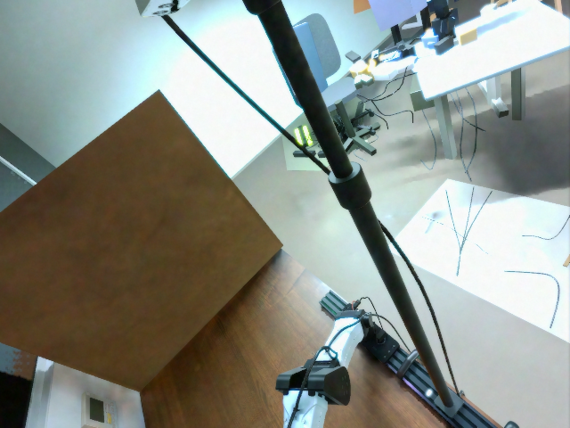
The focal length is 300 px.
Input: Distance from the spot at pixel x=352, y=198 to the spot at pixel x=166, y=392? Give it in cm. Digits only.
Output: 119.9
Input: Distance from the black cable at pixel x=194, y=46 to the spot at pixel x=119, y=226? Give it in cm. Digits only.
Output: 82.3
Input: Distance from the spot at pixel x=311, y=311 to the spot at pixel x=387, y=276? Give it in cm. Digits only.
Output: 73.5
